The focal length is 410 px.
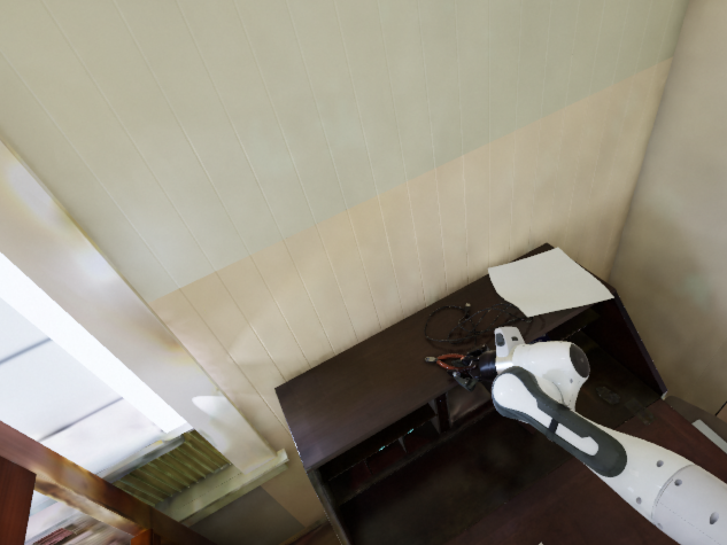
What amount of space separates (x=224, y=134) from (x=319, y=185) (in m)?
0.228

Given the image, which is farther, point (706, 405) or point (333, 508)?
point (706, 405)

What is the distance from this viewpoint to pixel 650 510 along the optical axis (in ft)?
1.968

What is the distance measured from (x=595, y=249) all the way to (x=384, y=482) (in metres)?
1.181

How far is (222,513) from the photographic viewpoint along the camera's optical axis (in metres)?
1.495

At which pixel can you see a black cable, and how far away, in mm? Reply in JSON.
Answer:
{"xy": [466, 309], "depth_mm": 1242}

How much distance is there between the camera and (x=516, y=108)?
1.037 metres

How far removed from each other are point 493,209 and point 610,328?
52.7cm

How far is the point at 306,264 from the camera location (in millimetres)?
1019

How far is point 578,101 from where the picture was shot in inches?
44.06

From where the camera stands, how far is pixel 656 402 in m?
1.200

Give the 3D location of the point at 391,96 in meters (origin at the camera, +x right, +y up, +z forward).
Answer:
(0.058, 0.371, 0.868)

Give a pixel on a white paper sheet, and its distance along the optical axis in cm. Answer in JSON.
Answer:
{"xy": [563, 275], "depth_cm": 127.2}

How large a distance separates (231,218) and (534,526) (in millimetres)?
1058

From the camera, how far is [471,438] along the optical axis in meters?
1.229

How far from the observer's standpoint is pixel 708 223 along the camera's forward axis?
1316 mm

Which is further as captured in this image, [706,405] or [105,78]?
[706,405]

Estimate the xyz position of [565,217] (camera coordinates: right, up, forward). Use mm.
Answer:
(688, 188, 1402)
